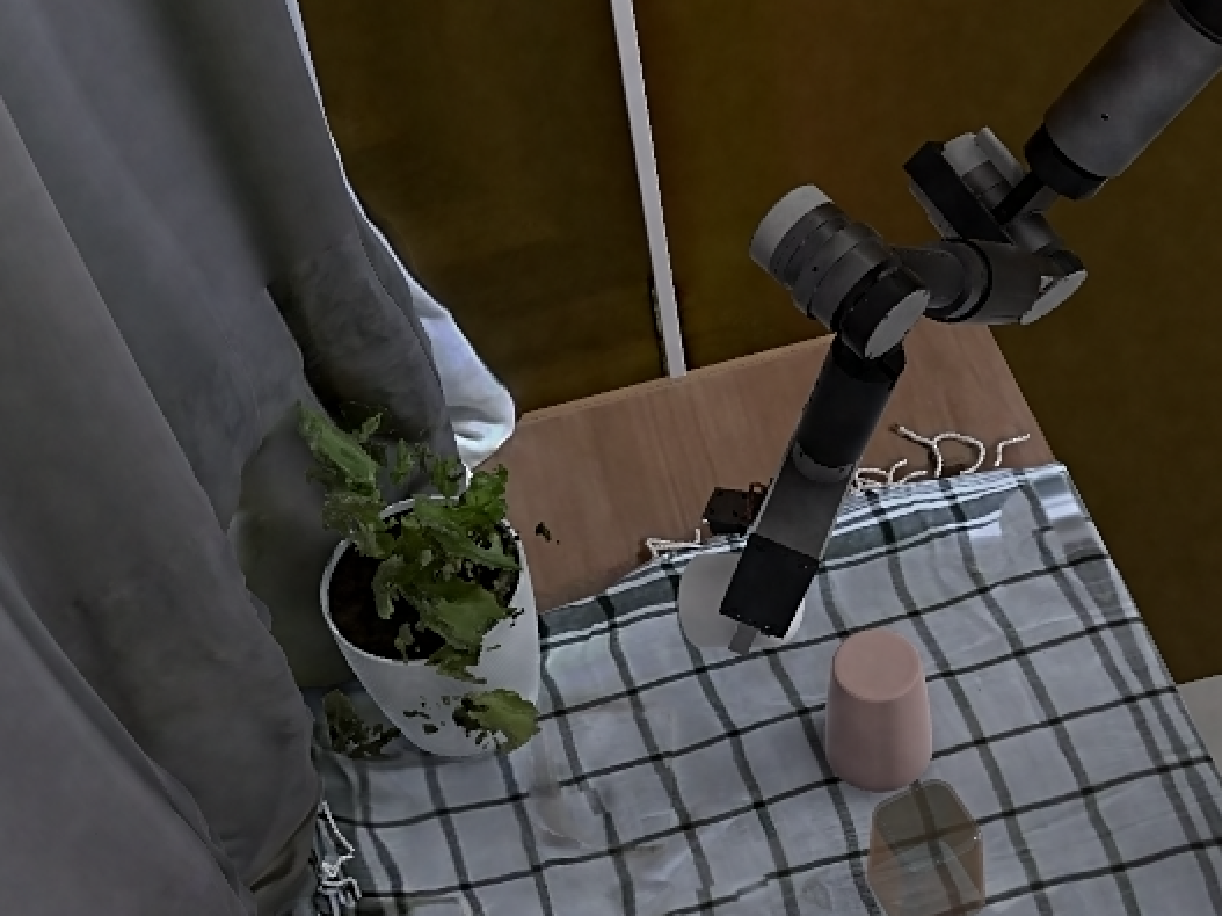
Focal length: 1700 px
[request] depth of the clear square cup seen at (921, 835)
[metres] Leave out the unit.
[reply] 1.071
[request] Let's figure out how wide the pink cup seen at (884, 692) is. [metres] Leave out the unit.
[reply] 0.069
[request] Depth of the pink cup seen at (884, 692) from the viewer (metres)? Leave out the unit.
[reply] 1.120
